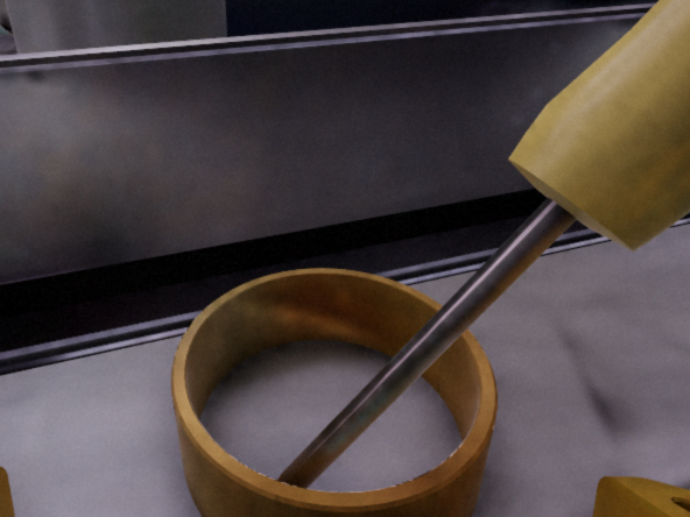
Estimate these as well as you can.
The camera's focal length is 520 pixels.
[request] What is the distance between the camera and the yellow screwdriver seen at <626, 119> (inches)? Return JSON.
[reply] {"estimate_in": 2.7}
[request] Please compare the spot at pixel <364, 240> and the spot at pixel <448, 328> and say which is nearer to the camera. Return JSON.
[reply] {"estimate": "spot at pixel <448, 328>"}
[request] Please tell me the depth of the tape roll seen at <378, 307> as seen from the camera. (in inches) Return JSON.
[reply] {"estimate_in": 5.8}
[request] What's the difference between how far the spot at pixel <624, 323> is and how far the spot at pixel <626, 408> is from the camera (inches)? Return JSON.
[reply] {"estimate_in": 1.1}
